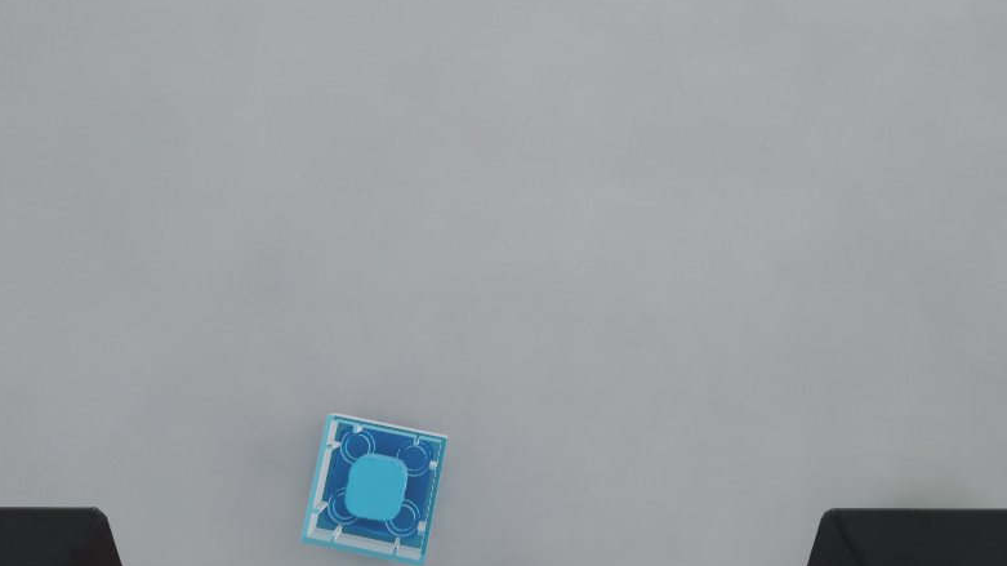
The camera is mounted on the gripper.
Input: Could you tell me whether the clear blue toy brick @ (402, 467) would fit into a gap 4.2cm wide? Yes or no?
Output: Yes
